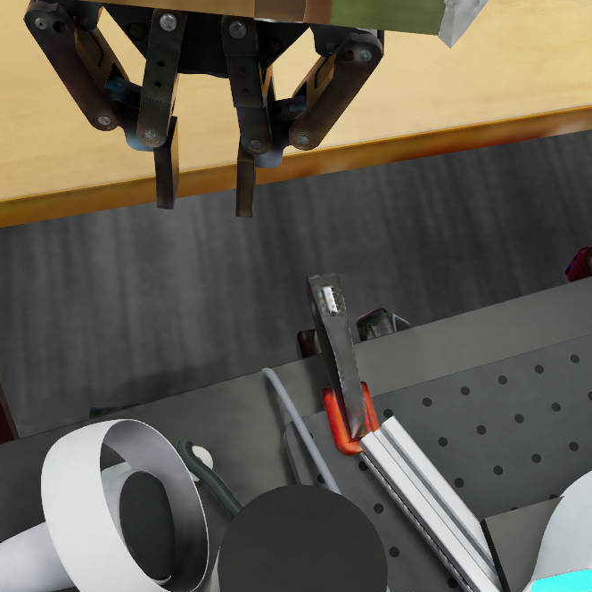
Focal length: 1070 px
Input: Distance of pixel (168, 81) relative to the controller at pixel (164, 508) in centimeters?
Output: around 23.0 centimetres
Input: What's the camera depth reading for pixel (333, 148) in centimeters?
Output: around 57.2 centimetres
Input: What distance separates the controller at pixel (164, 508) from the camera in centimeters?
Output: around 54.0 centimetres
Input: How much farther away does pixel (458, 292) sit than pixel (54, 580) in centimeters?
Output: around 100.7 centimetres
